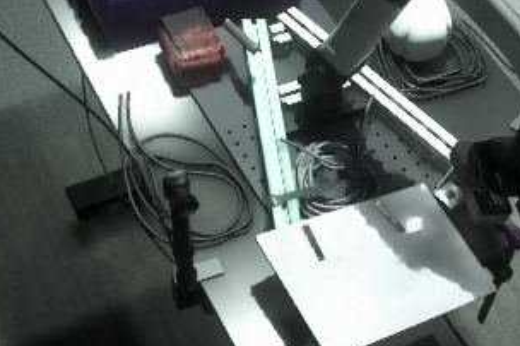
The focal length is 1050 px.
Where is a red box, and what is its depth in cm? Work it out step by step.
Location: (202, 47)
Edges: (181, 12), (201, 80)
Apparent size = sqrt((201 - 181)^2 + (80 - 12)^2) = 71 px
Actual size ≈ 10.9 cm
Distance = focal length * actual size / apparent size = 1050 * 10.9 / 71 = 161.2 cm
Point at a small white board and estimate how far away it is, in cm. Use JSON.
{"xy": [384, 292], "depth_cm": 141.8}
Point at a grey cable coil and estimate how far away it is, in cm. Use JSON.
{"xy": [342, 151], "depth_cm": 156.4}
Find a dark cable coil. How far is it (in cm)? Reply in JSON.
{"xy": [476, 62], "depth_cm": 173.9}
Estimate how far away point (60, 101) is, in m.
2.697
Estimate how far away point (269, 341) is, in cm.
139.9
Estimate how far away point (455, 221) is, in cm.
155.7
